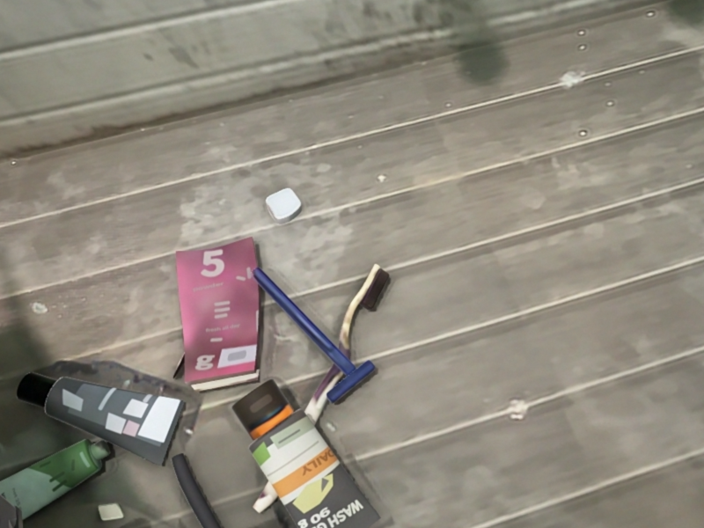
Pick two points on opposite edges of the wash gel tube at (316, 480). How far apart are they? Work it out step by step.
Real size ≈ 4.4 cm
Opposite edges: (283, 504), (340, 463)
Size in pixels = √((340 - 283)² + (504 - 463)²) = 70 px
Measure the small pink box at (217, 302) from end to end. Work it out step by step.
Real size ≈ 10.7 cm
Opposite edges: (216, 387), (219, 246)
Size in pixels = √((219 - 216)² + (387 - 246)²) = 141 px
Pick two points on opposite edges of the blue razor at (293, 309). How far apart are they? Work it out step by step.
Real size ≈ 11.3 cm
Opposite edges: (259, 267), (354, 386)
Size in pixels = √((354 - 259)² + (386 - 267)²) = 152 px
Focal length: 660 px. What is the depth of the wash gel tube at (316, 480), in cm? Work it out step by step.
Depth = focal length · real size / size in pixels = 660 · 4.4 / 70 = 41.5 cm
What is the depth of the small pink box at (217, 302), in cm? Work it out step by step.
Depth = focal length · real size / size in pixels = 660 · 10.7 / 141 = 50.1 cm
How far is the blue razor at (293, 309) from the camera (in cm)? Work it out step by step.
Depth = focal length · real size / size in pixels = 660 · 11.3 / 152 = 49.1 cm
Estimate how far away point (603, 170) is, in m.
0.555
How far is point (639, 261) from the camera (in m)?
0.518
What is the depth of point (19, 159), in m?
0.563
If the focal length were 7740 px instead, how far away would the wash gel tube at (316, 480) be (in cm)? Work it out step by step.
Depth = focal length · real size / size in pixels = 7740 · 4.4 / 70 = 486.5 cm
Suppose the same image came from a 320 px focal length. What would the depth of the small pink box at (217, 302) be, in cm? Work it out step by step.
Depth = focal length · real size / size in pixels = 320 · 10.7 / 141 = 24.3 cm
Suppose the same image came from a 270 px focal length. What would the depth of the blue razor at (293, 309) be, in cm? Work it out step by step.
Depth = focal length · real size / size in pixels = 270 · 11.3 / 152 = 20.1 cm
